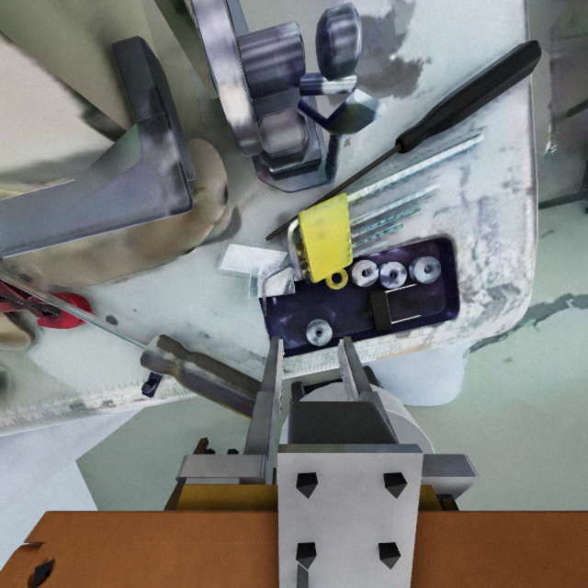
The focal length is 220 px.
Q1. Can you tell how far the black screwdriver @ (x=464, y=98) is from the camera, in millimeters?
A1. Around 139 mm.

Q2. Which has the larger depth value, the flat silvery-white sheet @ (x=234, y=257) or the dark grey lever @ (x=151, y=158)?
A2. The flat silvery-white sheet.

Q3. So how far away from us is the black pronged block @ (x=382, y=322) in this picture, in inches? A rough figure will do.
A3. Around 7 in.

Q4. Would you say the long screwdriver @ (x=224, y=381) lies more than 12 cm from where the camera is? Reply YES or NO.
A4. YES.

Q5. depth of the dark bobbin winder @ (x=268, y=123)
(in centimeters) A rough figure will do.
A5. Around 13 cm.

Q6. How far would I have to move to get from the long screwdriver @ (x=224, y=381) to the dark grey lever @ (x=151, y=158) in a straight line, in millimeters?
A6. Around 140 mm.

